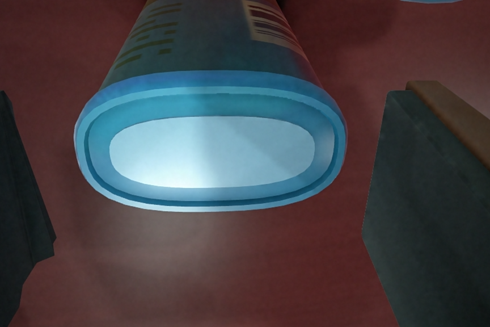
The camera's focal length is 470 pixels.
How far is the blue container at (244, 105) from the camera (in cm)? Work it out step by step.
Physical size ≈ 3.5 cm
Edge pixels: (85, 105), (337, 105)
Size in pixels = 337 - 85 = 252 px
Depth = focal length · physical size / size in pixels = 470 · 3.5 / 252 = 6.5 cm
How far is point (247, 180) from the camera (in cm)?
7.2
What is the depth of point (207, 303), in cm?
19.4
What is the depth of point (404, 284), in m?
0.058
